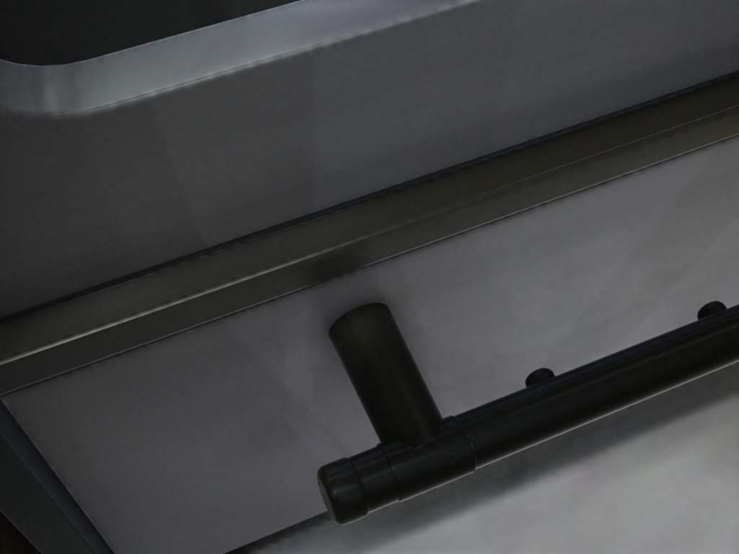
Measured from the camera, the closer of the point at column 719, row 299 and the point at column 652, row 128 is the point at column 652, row 128.
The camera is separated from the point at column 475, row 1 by 16 centimetres.
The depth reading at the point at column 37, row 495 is 22 centimetres.
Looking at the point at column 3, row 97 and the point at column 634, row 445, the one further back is the point at column 634, row 445.
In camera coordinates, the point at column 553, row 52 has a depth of 18 centimetres.
